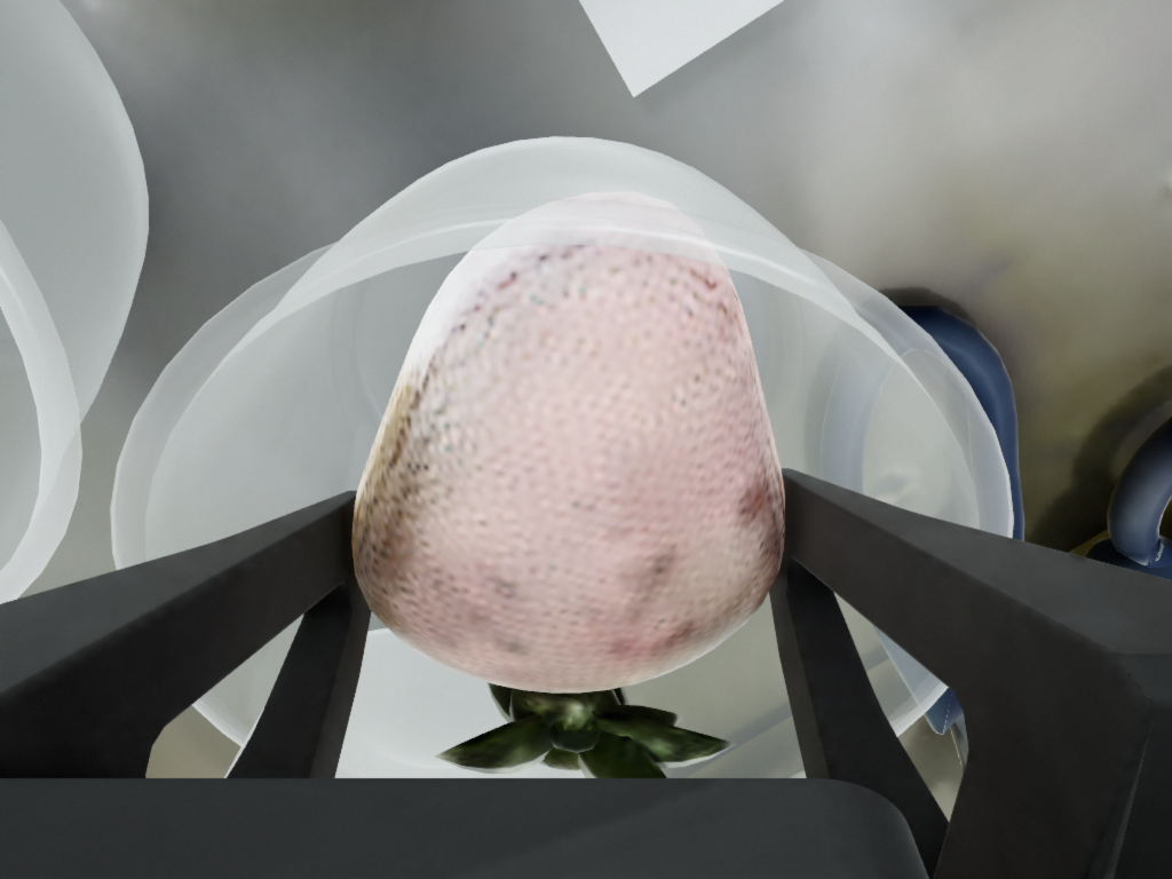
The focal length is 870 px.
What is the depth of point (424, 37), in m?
0.12
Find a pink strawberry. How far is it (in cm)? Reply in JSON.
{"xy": [577, 393], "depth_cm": 8.7}
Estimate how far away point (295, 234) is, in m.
0.13
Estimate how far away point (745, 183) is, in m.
0.13
